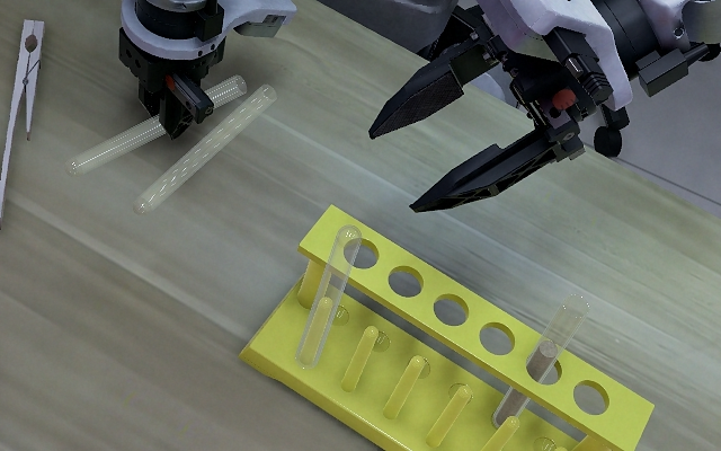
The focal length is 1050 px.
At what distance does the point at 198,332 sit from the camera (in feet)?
2.240

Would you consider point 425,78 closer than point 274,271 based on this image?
Yes

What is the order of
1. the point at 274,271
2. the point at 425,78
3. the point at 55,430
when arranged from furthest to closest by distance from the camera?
1. the point at 274,271
2. the point at 55,430
3. the point at 425,78

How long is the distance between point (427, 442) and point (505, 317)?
96 mm

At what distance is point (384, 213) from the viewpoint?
0.766m

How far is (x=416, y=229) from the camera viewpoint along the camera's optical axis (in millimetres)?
764

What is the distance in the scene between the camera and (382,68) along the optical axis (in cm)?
84.6

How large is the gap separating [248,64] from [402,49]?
0.131m

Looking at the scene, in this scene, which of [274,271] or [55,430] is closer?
[55,430]

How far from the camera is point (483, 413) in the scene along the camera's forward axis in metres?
0.674

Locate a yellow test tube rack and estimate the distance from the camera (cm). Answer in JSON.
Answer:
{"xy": [373, 379], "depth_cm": 67.2}

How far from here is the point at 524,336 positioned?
24.42 inches

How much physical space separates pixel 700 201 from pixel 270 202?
1.285 meters

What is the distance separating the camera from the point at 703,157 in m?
1.913

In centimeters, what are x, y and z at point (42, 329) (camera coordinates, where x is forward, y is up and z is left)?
(66.1, -6.6, 20.1)

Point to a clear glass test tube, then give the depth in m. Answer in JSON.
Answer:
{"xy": [557, 332], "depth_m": 0.568}

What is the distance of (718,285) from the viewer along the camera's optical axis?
2.597 feet

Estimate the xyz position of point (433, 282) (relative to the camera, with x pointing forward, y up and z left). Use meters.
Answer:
(0.628, -0.034, -0.044)

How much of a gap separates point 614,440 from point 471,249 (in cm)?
20.9
